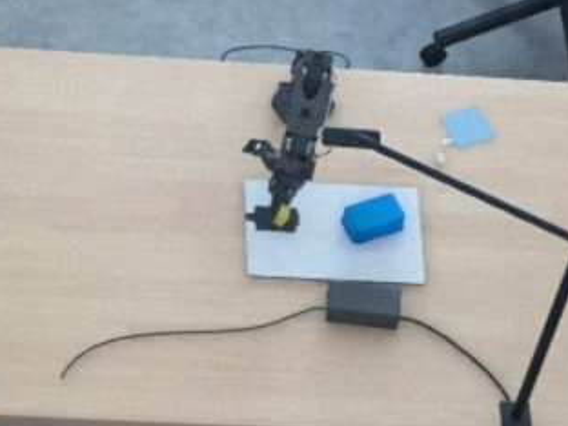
<question>Give me the depth of the dark grey ridged box seen at (385,303).</question>
<answer>4.37 m</answer>
<question>From the camera, how far is the blue square sheet seen at (476,128)?</question>
<answer>4.67 m</answer>
<question>what depth is pixel (388,59) at</question>
<answer>5.74 m</answer>
<question>What's the range from the camera to the blue rectangular bin seen at (383,215)?</question>
<answer>4.48 m</answer>
<question>Give the 3D distance separating the blue square sheet seen at (476,128) and pixel (317,259).</question>
<answer>0.42 m</answer>
<question>Estimate how far the dark grey ridged box seen at (385,303) lies from the blue rectangular bin seen at (383,215) in the physical scene.</question>
<answer>0.18 m</answer>
